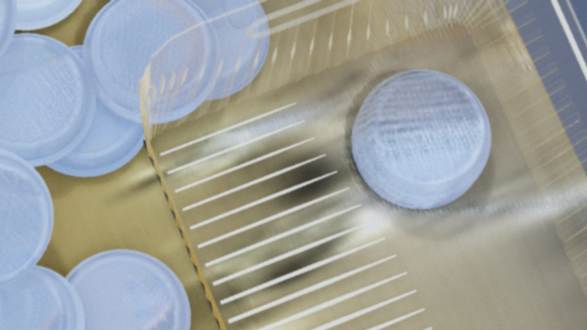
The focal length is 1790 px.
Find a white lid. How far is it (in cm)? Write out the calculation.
Position in the image: (100, 154)
Opposite edges: (79, 176), (122, 117)
Apparent size = sqrt((122 - 79)^2 + (176 - 117)^2) = 73 px
Physical size ≈ 4.6 cm
Depth = focal length * physical size / apparent size = 1790 * 4.6 / 73 = 112.8 cm
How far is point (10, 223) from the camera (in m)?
1.040
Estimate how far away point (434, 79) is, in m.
1.095
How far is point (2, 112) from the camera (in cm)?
107.8
